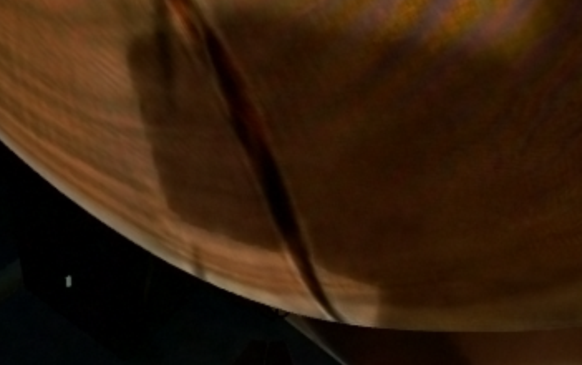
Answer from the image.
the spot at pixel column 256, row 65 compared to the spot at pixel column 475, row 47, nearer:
The spot at pixel column 475, row 47.
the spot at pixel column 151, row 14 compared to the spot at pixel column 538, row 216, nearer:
The spot at pixel column 538, row 216.
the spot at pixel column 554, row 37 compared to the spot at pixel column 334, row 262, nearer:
The spot at pixel column 554, row 37.
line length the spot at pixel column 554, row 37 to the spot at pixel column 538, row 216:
1.7in.
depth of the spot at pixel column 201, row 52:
5.1in.
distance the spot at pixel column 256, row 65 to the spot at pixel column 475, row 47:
2.1in.
